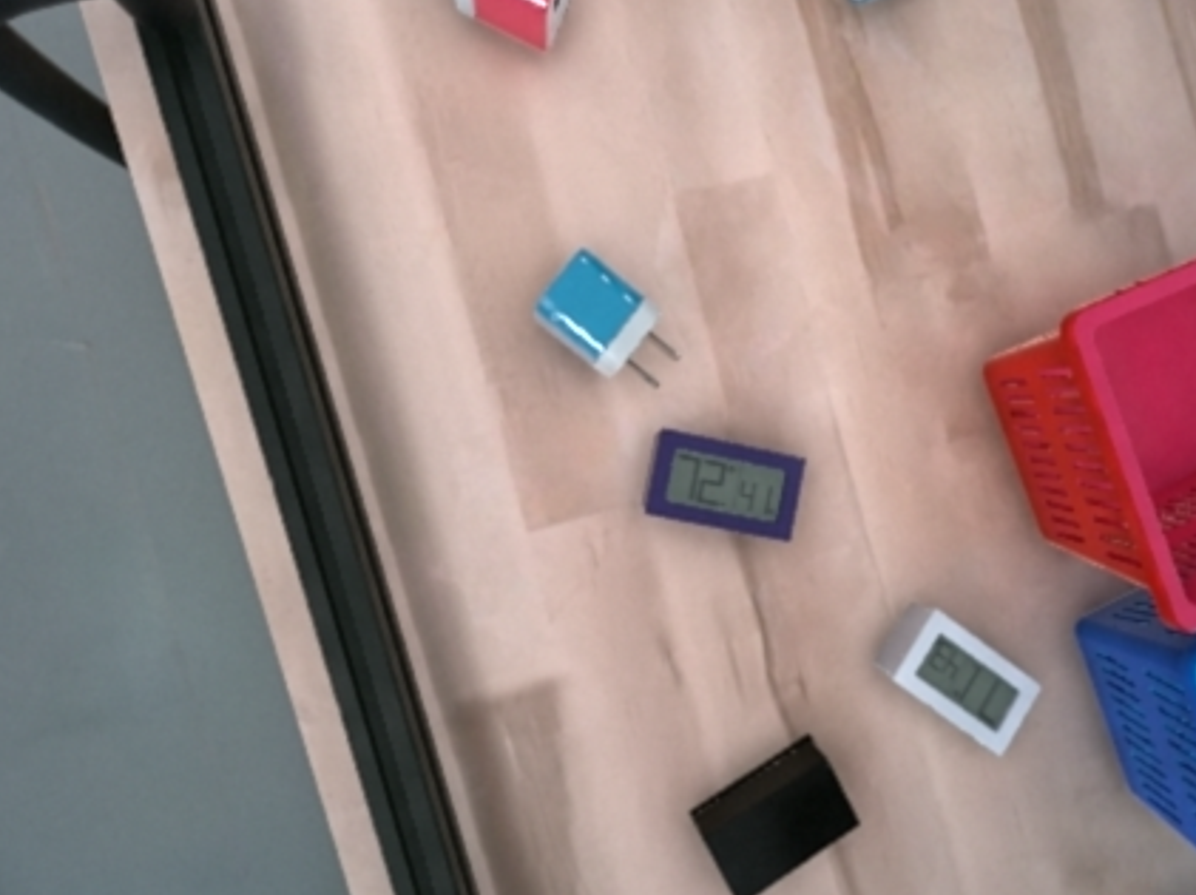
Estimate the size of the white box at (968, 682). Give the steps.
Actual size ≈ 5.9 cm
Endpoints: (894, 630), (1022, 721)
Size in pixels = √((1022 - 894)² + (721 - 630)²) = 157 px
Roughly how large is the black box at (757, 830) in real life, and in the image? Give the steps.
Actual size ≈ 5.4 cm
Endpoints: (713, 859), (837, 779)
Size in pixels = √((837 - 713)² + (859 - 779)²) = 148 px
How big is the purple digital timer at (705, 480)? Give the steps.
Actual size ≈ 5.8 cm
Endpoints: (648, 469), (797, 499)
Size in pixels = √((797 - 648)² + (499 - 469)²) = 152 px
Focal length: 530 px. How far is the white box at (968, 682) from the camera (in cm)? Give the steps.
Distance = focal length × actual size / size in pixels = 530 × 5.9 / 157 = 19.9 cm
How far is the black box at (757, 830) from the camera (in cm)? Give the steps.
Distance = focal length × actual size / size in pixels = 530 × 5.4 / 148 = 19.3 cm
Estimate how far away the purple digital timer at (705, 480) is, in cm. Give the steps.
Distance = focal length × actual size / size in pixels = 530 × 5.8 / 152 = 20.2 cm
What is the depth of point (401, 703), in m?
0.17
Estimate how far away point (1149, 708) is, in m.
0.20
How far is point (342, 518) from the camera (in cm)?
17.2
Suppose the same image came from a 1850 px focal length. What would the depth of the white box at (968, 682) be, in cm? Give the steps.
Distance = focal length × actual size / size in pixels = 1850 × 5.9 / 157 = 69.5 cm
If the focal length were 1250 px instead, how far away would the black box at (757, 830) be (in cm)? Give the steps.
Distance = focal length × actual size / size in pixels = 1250 × 5.4 / 148 = 45.6 cm
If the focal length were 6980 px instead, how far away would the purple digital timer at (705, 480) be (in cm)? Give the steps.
Distance = focal length × actual size / size in pixels = 6980 × 5.8 / 152 = 266.3 cm
